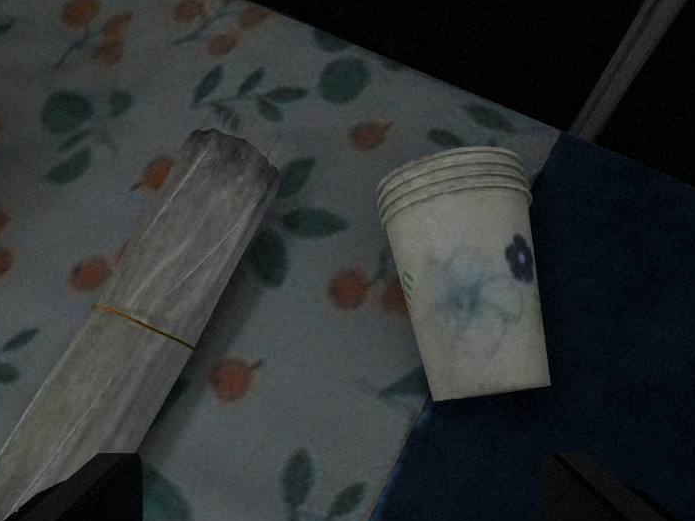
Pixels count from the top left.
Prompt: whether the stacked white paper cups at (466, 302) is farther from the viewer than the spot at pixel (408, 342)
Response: no

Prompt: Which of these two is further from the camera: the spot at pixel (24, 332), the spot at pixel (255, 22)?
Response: the spot at pixel (255, 22)

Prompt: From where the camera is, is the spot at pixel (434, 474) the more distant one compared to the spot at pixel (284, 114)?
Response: no

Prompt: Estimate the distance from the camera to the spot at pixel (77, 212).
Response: 31.8 cm

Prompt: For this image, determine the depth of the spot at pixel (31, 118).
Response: 34.5 cm

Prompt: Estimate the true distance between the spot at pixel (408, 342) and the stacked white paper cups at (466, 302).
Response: 5.9 cm

